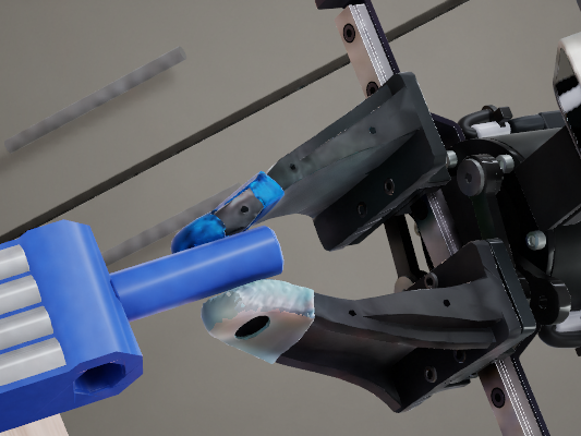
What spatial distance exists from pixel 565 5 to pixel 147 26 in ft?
0.938

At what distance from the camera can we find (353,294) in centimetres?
148.1

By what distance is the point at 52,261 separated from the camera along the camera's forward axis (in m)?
0.605

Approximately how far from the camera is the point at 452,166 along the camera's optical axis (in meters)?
0.689

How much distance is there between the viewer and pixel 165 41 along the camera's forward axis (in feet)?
5.041

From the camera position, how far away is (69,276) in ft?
1.978

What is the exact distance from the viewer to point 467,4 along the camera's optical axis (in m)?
1.466

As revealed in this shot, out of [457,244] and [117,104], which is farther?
[117,104]

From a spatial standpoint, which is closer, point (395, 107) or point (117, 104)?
point (395, 107)

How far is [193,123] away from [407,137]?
881mm

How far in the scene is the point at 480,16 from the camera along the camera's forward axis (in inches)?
57.57

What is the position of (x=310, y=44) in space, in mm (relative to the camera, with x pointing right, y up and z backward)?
(13, 114, -1501)

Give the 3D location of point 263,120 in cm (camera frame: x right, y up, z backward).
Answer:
(-1.8, 6.4, -150.9)

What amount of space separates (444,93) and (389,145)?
0.822 m

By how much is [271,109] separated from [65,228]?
901 mm

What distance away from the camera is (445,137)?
2.276 feet

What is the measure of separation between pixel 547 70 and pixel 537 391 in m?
0.202

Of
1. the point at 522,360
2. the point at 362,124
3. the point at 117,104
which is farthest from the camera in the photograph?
the point at 117,104

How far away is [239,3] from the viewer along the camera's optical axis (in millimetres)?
1520

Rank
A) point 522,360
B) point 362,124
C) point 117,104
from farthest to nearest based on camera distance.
point 117,104 > point 522,360 > point 362,124

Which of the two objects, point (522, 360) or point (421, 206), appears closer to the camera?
point (421, 206)

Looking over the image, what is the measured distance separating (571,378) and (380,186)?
0.785 m

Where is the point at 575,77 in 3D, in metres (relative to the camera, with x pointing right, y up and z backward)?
(0.075, 0.037, -0.610)
